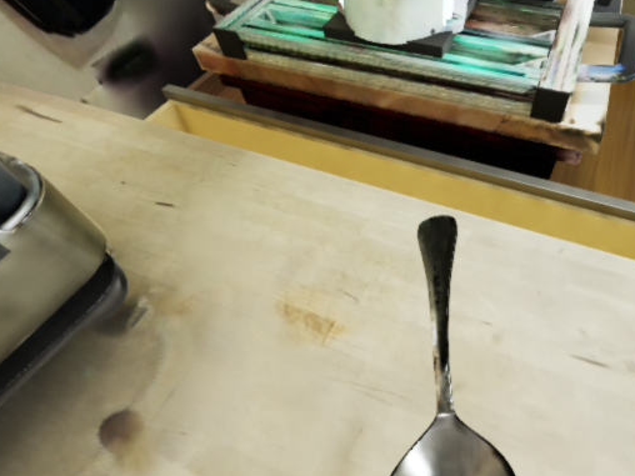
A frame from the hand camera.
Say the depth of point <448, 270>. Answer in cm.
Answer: Roughly 14.4 centimetres.
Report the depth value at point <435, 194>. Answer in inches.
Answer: Roughly 21.1 inches.
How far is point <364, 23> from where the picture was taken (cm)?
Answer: Roughly 51.8 centimetres.
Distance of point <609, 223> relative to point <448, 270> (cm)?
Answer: Roughly 40.5 centimetres.
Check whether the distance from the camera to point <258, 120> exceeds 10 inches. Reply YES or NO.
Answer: YES.
